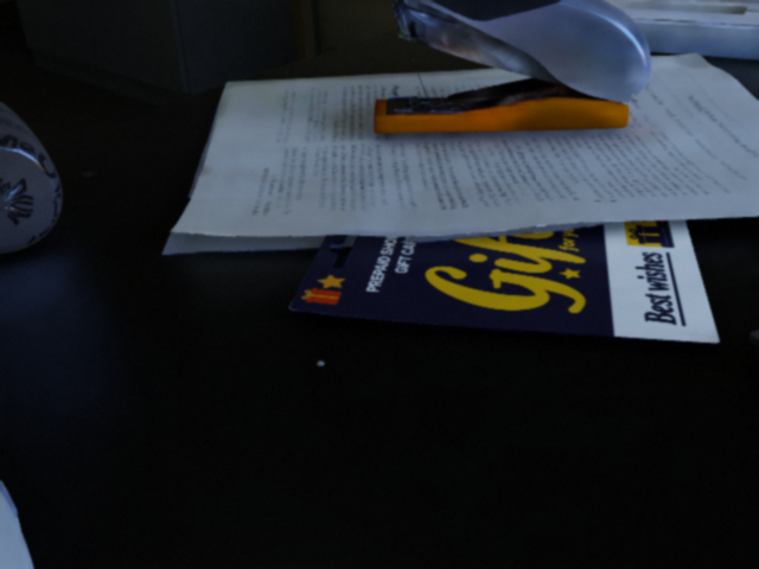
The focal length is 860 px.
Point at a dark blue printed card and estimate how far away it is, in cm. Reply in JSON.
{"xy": [437, 287], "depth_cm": 29.5}
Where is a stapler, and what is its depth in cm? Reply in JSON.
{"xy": [587, 89], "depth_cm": 40.4}
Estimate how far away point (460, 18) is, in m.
0.389
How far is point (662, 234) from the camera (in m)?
0.324
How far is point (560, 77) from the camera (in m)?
0.401
